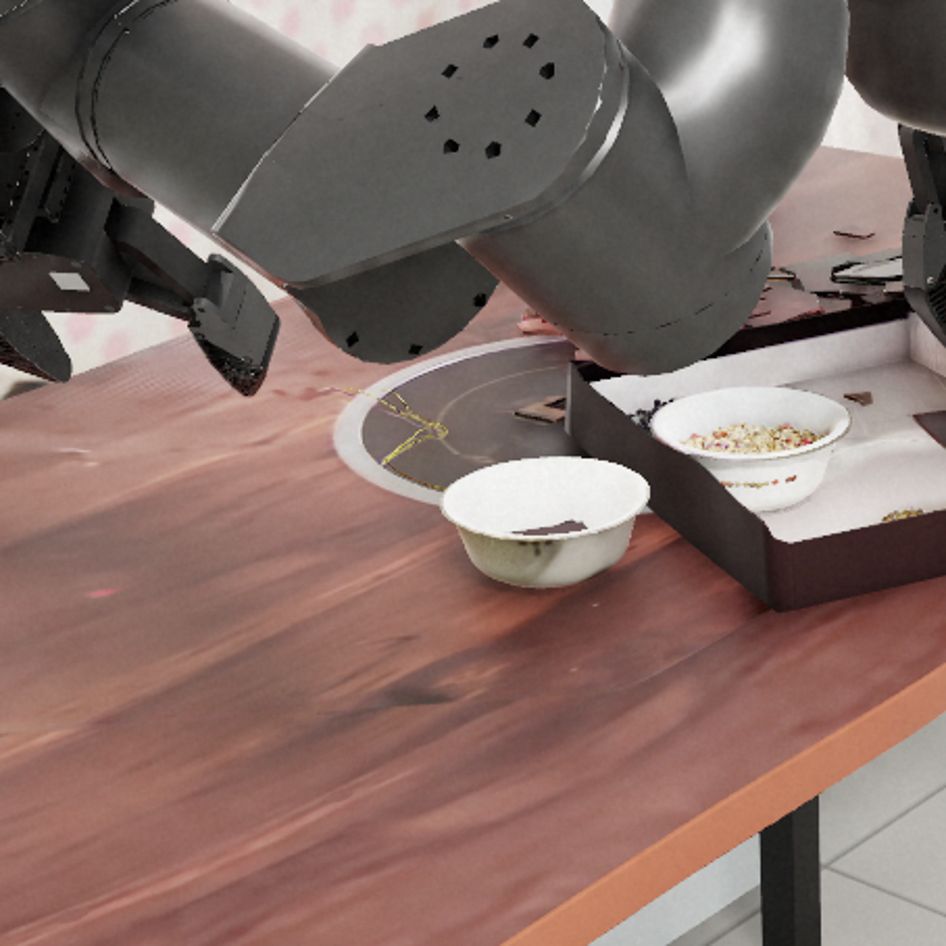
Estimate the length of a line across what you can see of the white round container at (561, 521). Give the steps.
Actual size ~ 9.4 cm
Endpoints: (452, 521), (633, 521)
Size in pixels = 633 - 452 = 181 px
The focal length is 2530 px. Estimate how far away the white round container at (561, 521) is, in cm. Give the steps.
Distance from the camera = focal length * actual size / size in pixels = 2530 * 9.4 / 181 = 131.4 cm
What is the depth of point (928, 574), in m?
1.307
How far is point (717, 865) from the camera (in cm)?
239.4
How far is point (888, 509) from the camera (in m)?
1.389
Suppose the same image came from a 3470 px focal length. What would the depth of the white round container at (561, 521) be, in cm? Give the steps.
Distance from the camera = focal length * actual size / size in pixels = 3470 * 9.4 / 181 = 180.2 cm
